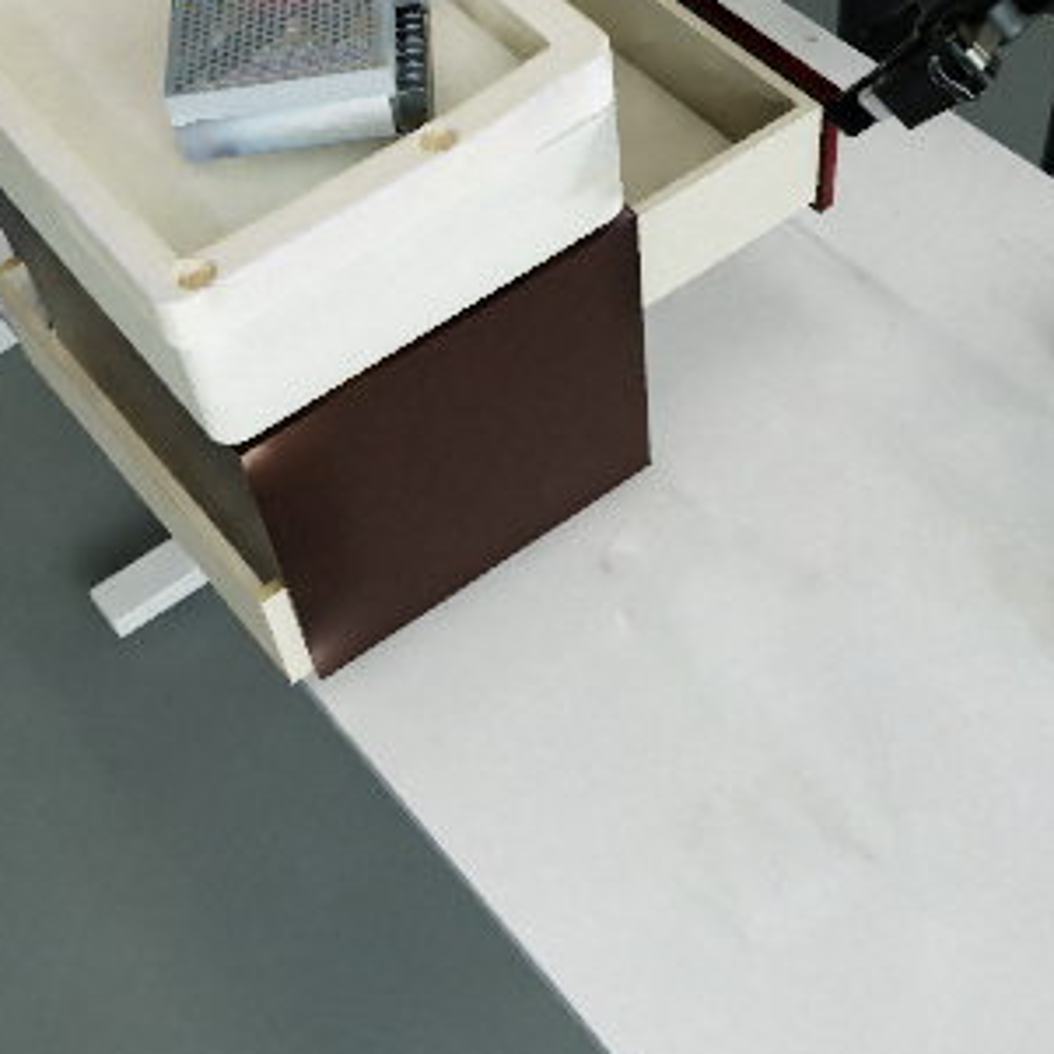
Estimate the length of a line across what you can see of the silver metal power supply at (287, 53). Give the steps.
Real span ≈ 13.1 cm
Edge pixels: (164, 70), (430, 35)
Span in pixels = √((430 − 164)² + (70 − 35)²) = 268 px
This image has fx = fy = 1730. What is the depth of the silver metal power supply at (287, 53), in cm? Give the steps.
Depth = focal length × real span ÷ span in pixels = 1730 × 13.1 ÷ 268 = 84.6 cm
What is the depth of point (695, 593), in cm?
99.3
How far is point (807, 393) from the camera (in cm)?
106.9
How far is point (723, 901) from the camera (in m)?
0.881
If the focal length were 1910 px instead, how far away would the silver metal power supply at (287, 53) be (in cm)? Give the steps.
Depth = focal length × real span ÷ span in pixels = 1910 × 13.1 ÷ 268 = 93.4 cm
